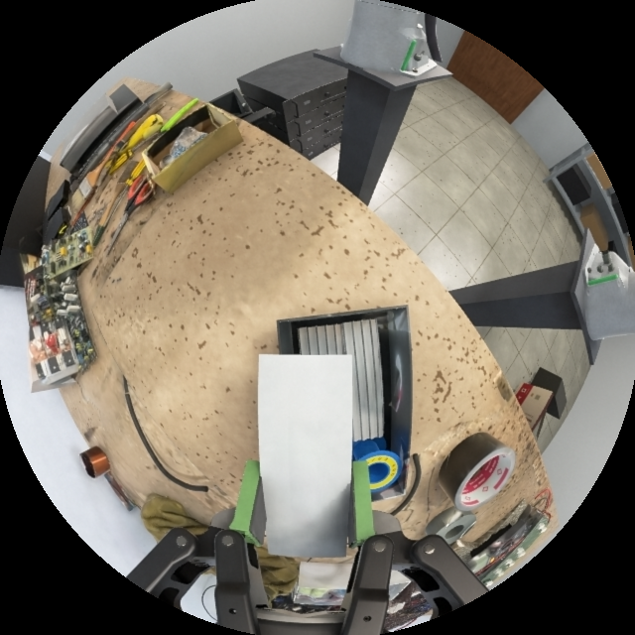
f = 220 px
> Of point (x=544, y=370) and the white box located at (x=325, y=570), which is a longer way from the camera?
That's point (x=544, y=370).
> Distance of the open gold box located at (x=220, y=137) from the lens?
Roughly 18.9 centimetres.
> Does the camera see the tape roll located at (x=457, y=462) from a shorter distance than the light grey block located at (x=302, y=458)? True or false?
False.
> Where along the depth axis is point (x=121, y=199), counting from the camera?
Its depth is about 22.0 centimetres.
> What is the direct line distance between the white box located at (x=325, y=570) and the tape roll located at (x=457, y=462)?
~27.9 centimetres
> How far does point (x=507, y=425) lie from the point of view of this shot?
The camera is 20.6 centimetres from point (x=507, y=425).
